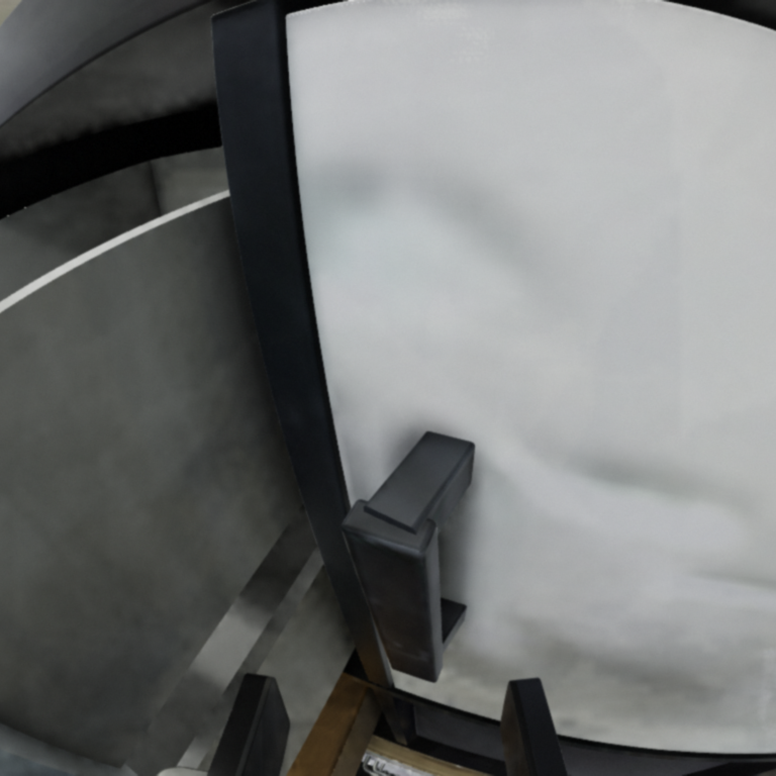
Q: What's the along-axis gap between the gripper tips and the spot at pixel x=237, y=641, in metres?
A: 0.143 metres.
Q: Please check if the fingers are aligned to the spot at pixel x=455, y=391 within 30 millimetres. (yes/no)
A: No.
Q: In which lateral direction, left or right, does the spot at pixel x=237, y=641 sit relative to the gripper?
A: Left.
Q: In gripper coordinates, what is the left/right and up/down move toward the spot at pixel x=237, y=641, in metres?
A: Left: 0.120 metres; down: 0.142 metres.
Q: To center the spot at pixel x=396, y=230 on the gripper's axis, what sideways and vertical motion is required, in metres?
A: Right: 0.002 metres; up: 0.100 metres.
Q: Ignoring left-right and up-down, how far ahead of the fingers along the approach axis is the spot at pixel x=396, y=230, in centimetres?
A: 0.7 centimetres.
